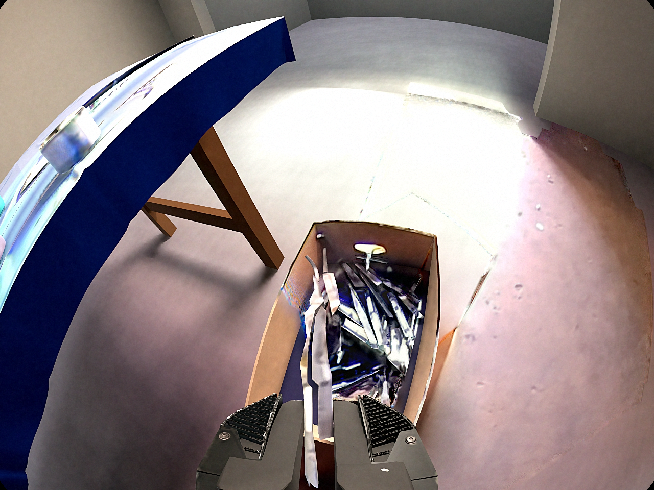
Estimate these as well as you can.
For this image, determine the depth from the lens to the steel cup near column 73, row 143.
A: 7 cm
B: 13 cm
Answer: B
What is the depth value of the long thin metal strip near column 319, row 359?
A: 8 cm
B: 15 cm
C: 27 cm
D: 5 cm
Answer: B
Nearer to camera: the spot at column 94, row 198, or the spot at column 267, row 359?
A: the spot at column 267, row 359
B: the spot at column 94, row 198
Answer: B
